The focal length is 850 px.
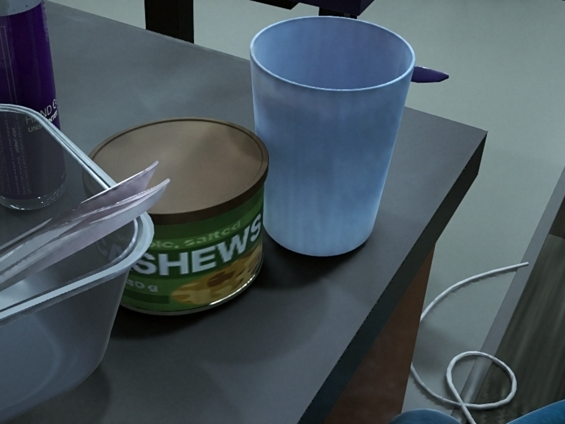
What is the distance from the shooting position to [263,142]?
0.474 m

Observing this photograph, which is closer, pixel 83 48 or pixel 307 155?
pixel 307 155

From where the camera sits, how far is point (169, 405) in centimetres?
41.6

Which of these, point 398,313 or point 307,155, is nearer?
point 307,155

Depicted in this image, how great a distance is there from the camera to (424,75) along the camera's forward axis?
116.5 cm

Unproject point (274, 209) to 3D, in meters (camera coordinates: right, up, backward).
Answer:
(-0.005, 0.002, -0.497)

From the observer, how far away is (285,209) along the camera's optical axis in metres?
0.490

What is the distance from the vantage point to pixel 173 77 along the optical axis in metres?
0.680

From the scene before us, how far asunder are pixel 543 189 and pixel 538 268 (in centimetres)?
31.6

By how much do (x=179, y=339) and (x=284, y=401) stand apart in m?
0.069

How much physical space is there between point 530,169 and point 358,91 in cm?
184.4

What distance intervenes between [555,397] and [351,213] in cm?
122.4

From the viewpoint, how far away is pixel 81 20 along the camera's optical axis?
757 mm

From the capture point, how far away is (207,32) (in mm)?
2718

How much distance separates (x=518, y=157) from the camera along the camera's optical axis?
2.216 m

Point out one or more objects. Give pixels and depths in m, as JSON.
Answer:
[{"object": "translucent blue cup", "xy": [346, 91], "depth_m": 0.428}]

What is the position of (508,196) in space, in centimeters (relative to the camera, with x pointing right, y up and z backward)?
(55.0, 3.8, -207.3)

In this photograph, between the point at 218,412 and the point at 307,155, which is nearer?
the point at 218,412
